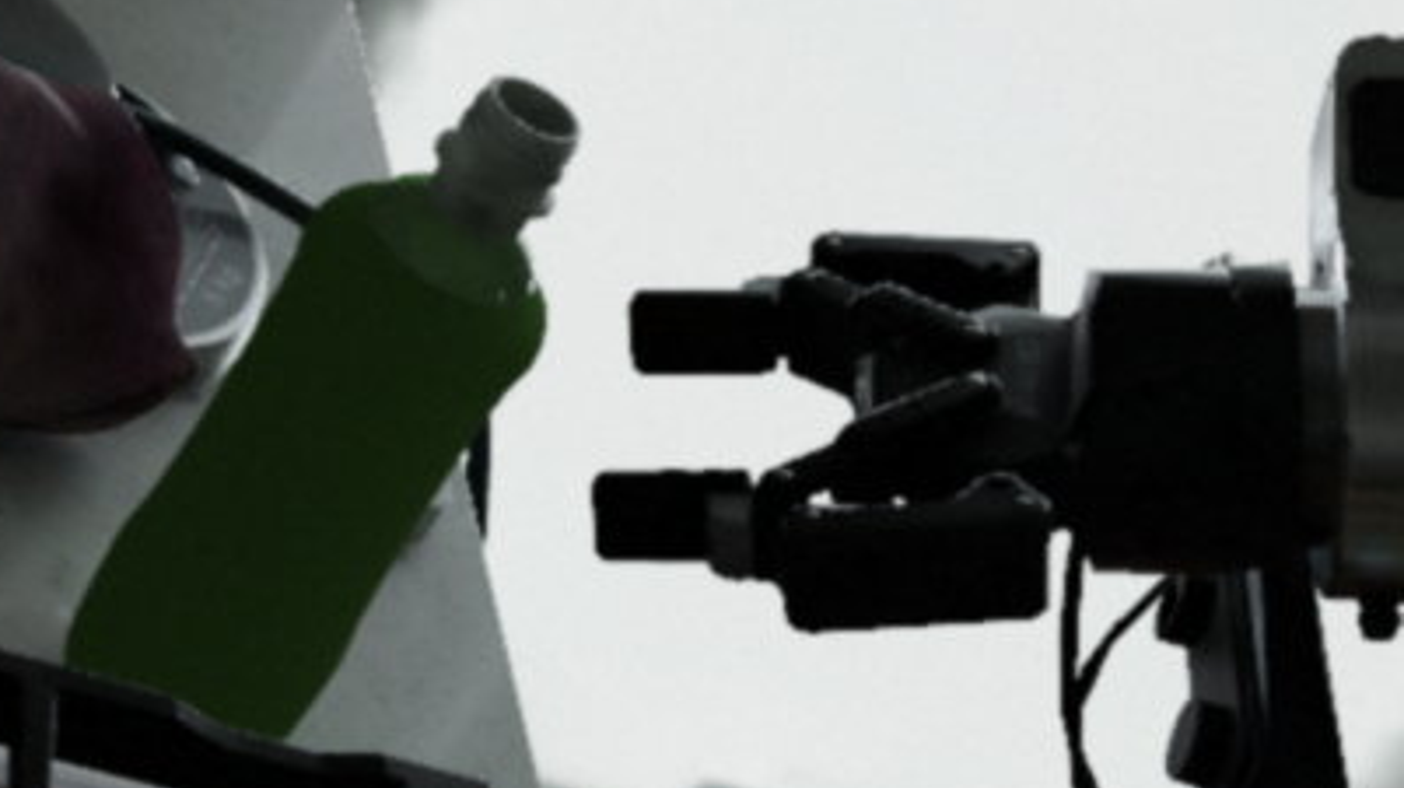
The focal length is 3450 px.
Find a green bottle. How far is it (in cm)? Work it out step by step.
Location: (274, 541)
Edge pixels: (248, 343), (454, 467)
Apparent size = sqrt((454 - 248)^2 + (467 - 343)^2) = 240 px
Physical size ≈ 5.9 cm
Depth = focal length * physical size / apparent size = 3450 * 5.9 / 240 = 84.8 cm
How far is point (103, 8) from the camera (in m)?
1.182
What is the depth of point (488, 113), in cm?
80.7
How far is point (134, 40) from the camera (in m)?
1.176
